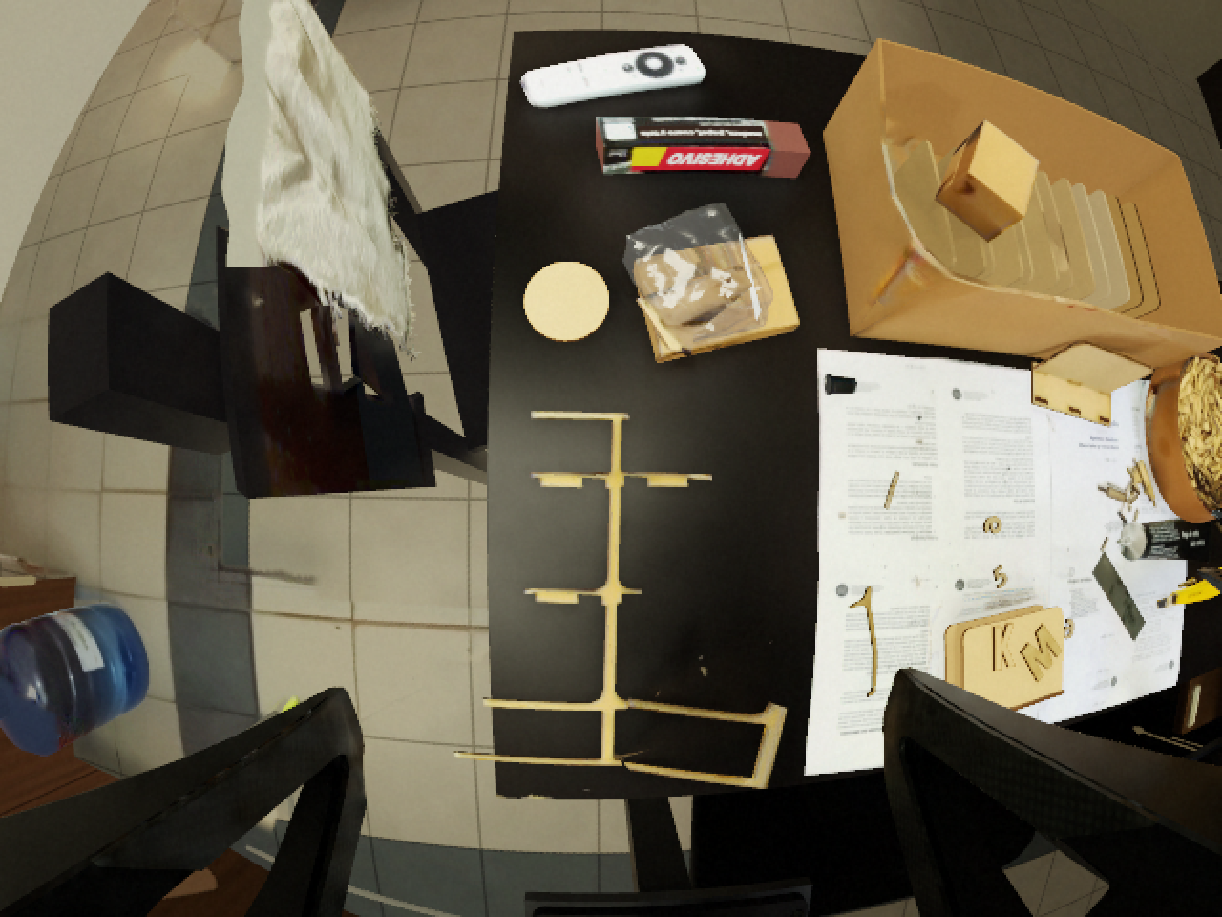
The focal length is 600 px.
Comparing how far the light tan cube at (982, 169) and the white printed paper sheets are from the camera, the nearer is the light tan cube.
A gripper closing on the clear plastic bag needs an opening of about 72mm.
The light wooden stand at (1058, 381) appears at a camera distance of 390mm.
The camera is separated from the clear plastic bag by 324mm.
